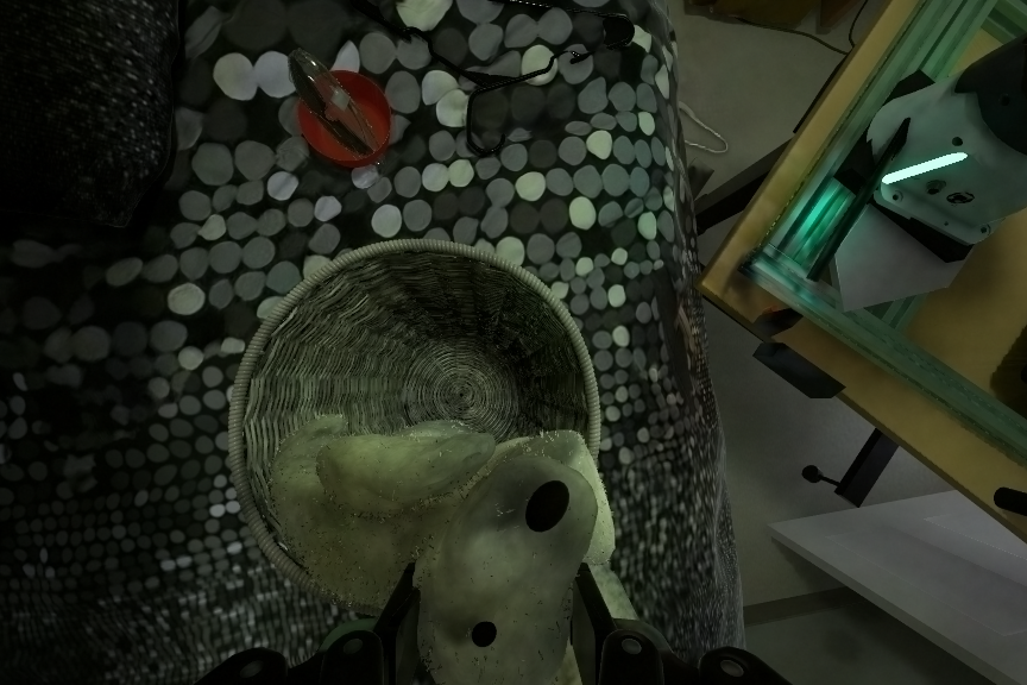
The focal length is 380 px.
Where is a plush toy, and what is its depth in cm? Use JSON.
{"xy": [455, 506], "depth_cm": 15.9}
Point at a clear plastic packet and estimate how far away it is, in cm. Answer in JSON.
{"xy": [335, 100], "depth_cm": 48.2}
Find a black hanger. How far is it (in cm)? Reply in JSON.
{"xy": [495, 82], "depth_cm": 53.8}
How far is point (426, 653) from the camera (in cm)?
10.5
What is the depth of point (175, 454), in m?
0.509
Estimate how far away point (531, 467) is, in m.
0.114
